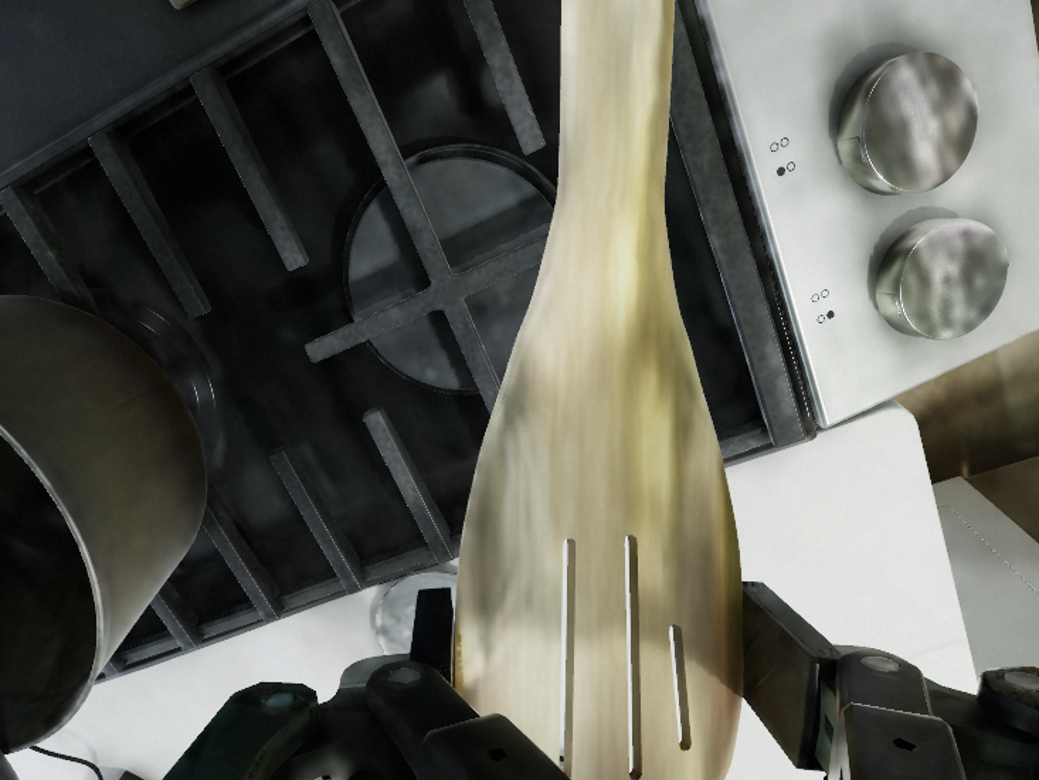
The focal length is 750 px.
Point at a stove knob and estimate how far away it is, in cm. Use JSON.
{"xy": [882, 134], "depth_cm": 31.2}
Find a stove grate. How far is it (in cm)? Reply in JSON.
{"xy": [230, 118], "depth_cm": 32.9}
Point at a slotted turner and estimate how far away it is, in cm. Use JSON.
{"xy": [596, 387], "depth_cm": 14.1}
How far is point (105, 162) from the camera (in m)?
0.343
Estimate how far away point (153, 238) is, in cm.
35.5
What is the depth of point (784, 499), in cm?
40.2
